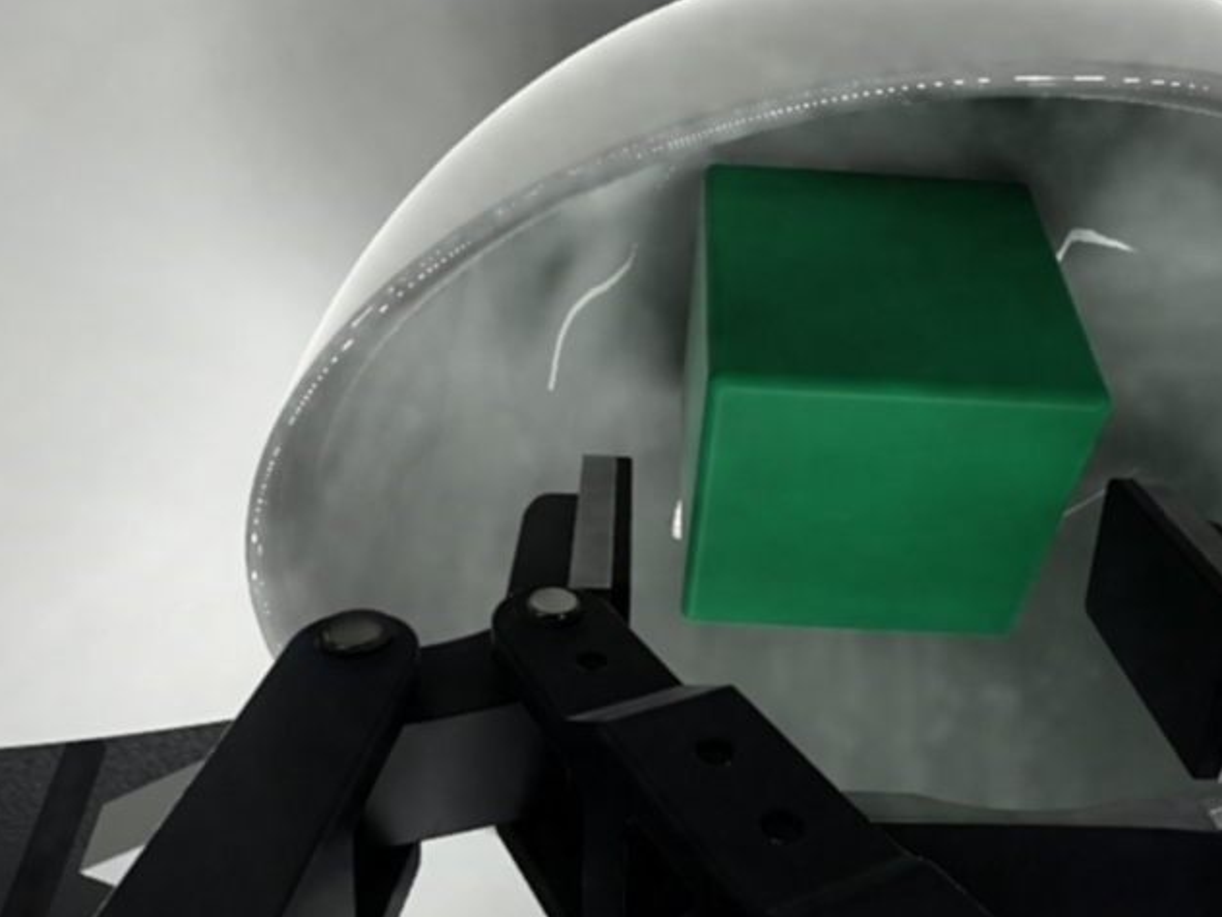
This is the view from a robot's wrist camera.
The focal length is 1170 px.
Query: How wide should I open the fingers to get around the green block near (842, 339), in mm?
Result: Maybe 56 mm.
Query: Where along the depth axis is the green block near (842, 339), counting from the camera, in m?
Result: Looks like 0.147 m.
